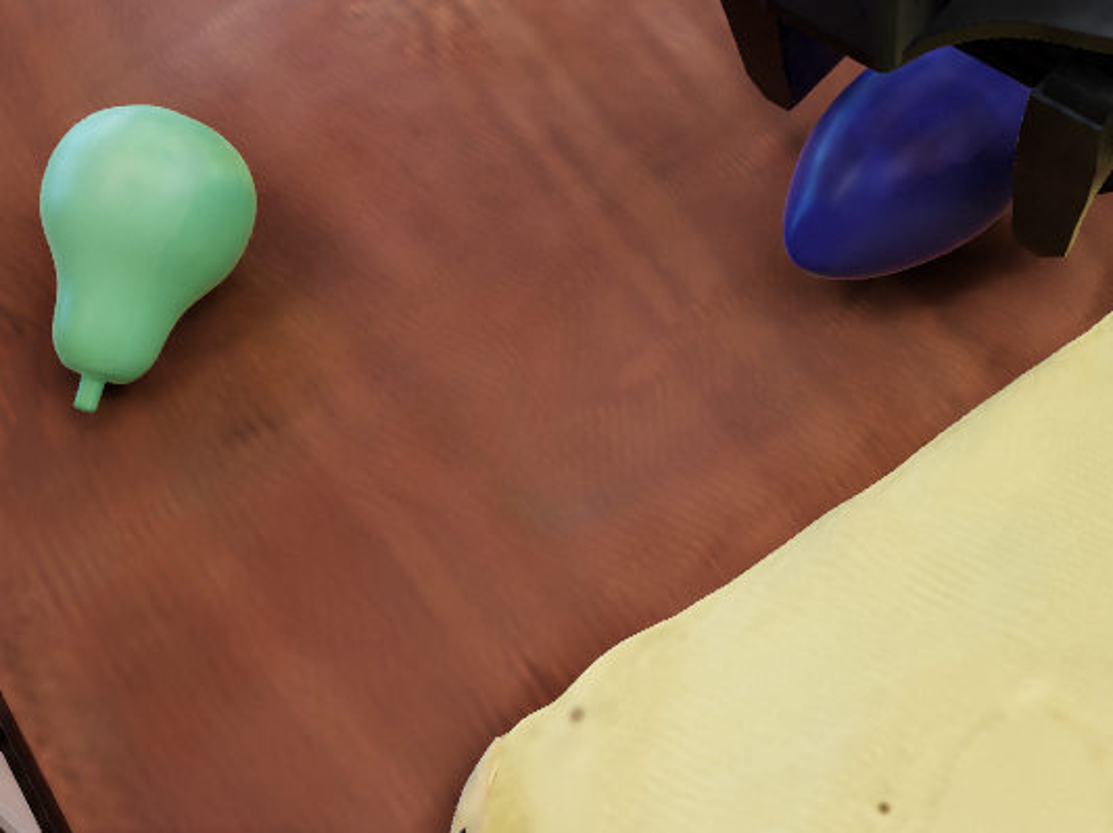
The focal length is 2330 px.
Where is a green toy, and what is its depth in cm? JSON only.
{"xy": [132, 193], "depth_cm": 43.6}
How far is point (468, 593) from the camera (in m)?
0.429
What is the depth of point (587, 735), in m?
0.403
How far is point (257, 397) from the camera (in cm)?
45.5
